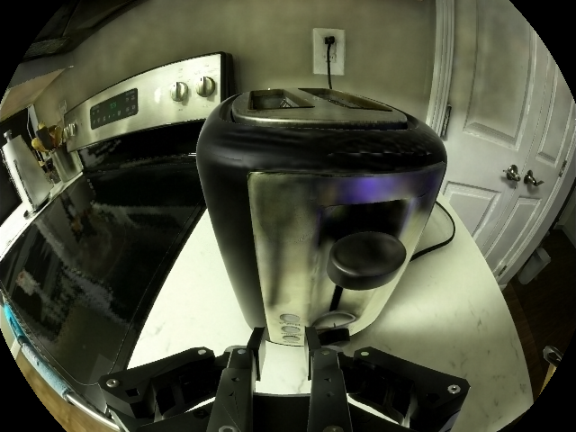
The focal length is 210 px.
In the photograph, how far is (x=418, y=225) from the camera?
3.74 inches

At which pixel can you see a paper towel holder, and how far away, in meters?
[47, 201], 0.428 meters

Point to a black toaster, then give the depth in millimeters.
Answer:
(346, 221), 92 millimeters

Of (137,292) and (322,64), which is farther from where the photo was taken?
(322,64)

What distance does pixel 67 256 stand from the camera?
256 millimetres

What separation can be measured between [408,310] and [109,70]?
3.264ft

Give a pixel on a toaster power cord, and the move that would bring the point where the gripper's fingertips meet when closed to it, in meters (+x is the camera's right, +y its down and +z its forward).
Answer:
(415,255), offset (0.179, -0.032, 0.127)

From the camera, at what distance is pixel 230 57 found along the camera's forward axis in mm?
394

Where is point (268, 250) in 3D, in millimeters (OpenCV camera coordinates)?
(-8, 15, 90)

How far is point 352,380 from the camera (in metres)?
0.08

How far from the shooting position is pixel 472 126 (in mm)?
448

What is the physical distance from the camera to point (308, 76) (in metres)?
0.46

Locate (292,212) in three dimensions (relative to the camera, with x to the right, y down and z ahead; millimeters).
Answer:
(1, -1, 76)

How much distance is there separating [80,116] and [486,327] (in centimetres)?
109.6

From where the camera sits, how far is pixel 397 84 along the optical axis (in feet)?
1.42

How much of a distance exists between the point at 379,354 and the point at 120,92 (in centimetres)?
71.3

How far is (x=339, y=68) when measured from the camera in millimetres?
427

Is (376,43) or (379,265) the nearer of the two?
(379,265)

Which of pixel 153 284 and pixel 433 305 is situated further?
pixel 153 284

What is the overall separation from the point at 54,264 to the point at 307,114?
531 mm
